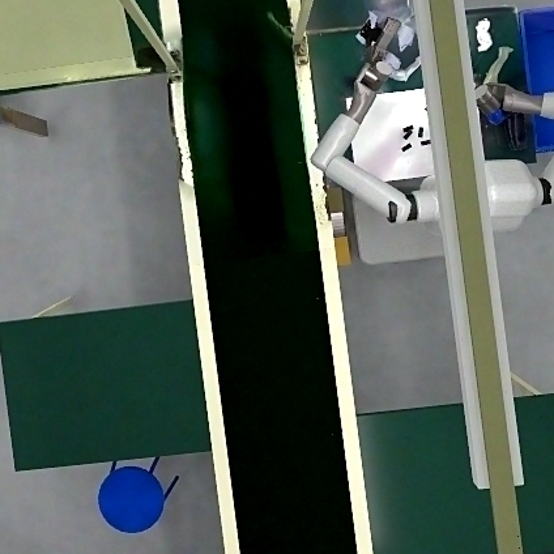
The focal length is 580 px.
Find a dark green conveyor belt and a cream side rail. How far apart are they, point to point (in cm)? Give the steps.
Dark green conveyor belt: at (235, 5), depth ≈ 228.1 cm
Cream side rail: at (318, 199), depth ≈ 226.6 cm
Gap in the image plane ≈ 82.3 cm
Depth gap = 228.1 - 226.6 = 1.5 cm
Distance = √(gap in the image plane² + depth gap²) = √(82.3² + 1.5²) = 82.3 cm
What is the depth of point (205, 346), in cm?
229.1
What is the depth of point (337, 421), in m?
2.273
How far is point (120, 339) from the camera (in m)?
2.309
